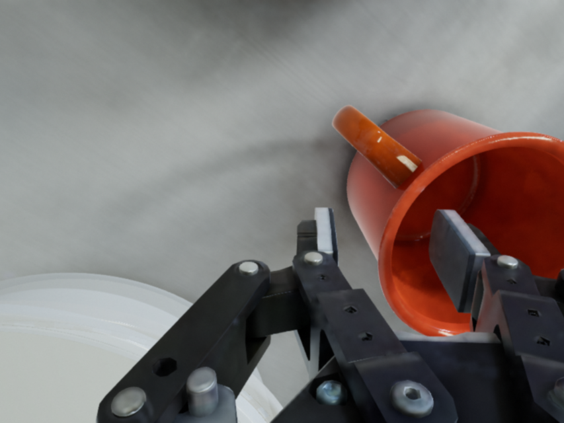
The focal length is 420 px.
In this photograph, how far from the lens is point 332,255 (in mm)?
130

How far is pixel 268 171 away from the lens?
224 millimetres

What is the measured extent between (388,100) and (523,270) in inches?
4.89

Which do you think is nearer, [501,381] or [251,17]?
[501,381]

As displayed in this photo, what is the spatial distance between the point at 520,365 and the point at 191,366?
62 millimetres

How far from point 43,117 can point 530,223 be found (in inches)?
9.24

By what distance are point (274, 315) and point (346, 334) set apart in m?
0.04

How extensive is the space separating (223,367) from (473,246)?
8.4 cm

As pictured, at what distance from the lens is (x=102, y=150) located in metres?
0.21

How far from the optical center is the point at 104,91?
20.1 cm

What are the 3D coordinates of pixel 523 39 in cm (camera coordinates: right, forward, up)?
(12.2, 20.9, 8.6)

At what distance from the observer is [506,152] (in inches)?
7.87

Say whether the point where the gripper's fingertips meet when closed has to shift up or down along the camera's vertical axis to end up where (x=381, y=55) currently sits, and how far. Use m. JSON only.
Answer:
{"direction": "up", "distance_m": 0.083}

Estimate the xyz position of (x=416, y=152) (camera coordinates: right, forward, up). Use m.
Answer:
(0.054, 0.170, 0.024)

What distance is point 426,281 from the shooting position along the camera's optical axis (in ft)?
0.69

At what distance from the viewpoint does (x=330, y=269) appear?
0.379 ft

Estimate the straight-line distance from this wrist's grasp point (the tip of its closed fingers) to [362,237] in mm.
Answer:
81

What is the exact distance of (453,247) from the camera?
0.460 feet

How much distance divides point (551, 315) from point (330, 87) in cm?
15.0

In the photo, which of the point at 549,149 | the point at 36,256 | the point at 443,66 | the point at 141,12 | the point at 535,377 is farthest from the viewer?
the point at 36,256

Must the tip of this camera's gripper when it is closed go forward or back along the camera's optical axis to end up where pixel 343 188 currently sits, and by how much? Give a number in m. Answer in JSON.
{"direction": "forward", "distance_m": 0.066}

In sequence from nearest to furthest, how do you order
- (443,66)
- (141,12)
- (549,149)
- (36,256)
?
(549,149) < (141,12) < (443,66) < (36,256)

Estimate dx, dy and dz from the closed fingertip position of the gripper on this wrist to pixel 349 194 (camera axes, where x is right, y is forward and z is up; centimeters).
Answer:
(-0.3, 5.7, 1.6)

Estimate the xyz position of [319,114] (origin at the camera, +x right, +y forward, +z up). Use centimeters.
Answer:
(1.9, 21.5, 5.0)

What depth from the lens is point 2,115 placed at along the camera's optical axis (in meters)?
0.20

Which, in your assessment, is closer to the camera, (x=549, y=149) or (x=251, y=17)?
(x=549, y=149)

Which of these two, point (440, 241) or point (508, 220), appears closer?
point (440, 241)
